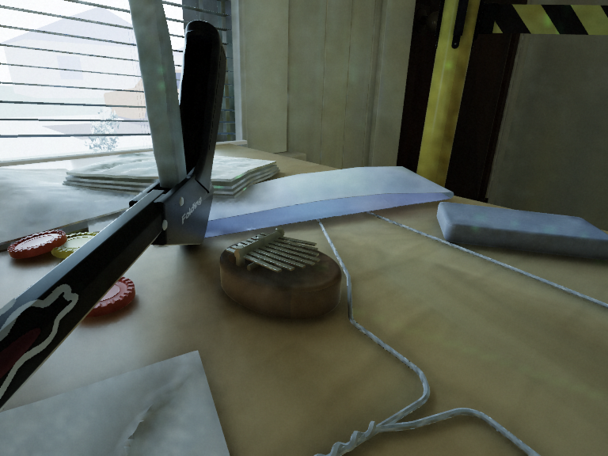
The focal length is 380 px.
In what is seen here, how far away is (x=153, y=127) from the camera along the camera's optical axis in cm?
19.3

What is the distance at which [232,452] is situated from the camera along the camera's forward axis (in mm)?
117

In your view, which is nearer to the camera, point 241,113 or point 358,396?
point 358,396

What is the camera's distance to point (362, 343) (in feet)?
0.550

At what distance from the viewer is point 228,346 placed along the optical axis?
16.3cm

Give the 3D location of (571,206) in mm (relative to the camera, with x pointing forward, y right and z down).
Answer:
(1628, 1159, -94)

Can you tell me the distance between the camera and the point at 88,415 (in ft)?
0.406

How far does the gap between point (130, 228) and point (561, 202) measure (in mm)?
1921

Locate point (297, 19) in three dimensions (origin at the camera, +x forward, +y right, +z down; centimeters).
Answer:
(75.4, -1.4, -41.9)

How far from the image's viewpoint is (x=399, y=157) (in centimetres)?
117.3

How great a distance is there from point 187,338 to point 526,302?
177mm

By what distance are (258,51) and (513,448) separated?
721 mm

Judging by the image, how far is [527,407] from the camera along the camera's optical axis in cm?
13.6

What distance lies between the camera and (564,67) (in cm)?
153.1

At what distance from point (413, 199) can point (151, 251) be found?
0.767 feet

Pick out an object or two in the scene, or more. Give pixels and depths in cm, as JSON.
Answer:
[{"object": "grey eraser", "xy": [557, 235], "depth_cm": 25.6}, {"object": "brown thumb piano", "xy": [315, 286], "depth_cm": 17.8}, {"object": "long white paper strip", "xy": [267, 192], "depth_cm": 33.2}, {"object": "red disc", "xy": [36, 242], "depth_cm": 24.1}, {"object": "white wire", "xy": [346, 448], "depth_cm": 11.6}]

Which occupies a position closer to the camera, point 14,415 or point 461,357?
point 14,415

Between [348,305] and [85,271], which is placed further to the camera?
[348,305]
